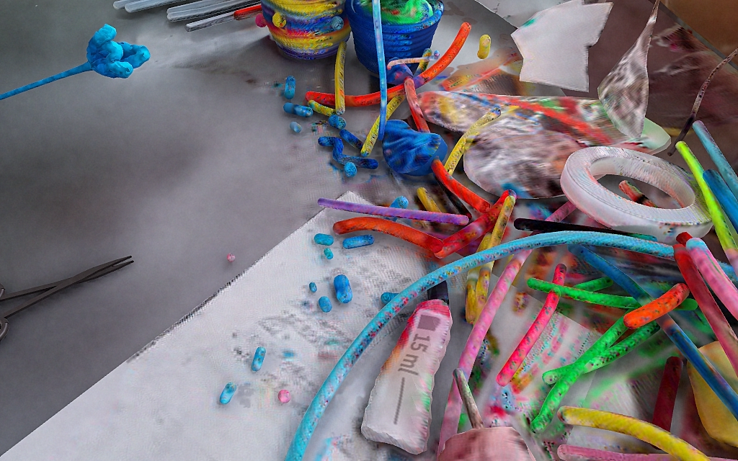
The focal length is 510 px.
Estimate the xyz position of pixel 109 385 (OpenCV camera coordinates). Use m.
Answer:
(-0.112, 0.067, 0.221)

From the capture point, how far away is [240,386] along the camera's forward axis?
0.722 feet

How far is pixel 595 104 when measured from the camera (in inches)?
13.16

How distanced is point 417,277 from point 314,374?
73 millimetres

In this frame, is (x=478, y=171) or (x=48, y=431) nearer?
(x=48, y=431)

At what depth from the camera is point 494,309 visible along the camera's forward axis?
22.6cm

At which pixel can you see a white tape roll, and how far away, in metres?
[578, 186], 0.265 metres

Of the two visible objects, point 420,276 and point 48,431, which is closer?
point 48,431

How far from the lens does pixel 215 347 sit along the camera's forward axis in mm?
233

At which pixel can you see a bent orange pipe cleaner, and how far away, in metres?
[421,241], 0.264 metres

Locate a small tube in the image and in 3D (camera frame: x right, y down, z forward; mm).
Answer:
[390,409], at (9, 71, 204)

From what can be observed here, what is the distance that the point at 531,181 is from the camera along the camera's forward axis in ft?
0.984

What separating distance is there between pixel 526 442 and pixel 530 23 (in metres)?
0.315

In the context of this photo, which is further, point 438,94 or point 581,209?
point 438,94

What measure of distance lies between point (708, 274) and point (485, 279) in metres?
0.089

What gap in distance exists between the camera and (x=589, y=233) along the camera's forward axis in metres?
0.242

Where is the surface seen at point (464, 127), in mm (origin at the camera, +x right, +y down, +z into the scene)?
(61, -66, 328)

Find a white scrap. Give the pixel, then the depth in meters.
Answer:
(549, 35), 0.378 meters

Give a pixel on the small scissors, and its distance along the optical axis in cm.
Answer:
(55,289), 25.3 cm

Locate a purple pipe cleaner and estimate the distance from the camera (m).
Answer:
[323,203], 0.286 m

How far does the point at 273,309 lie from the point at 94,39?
0.166 m

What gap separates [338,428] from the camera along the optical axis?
20.7cm

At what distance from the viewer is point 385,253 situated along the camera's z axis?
27.2 centimetres
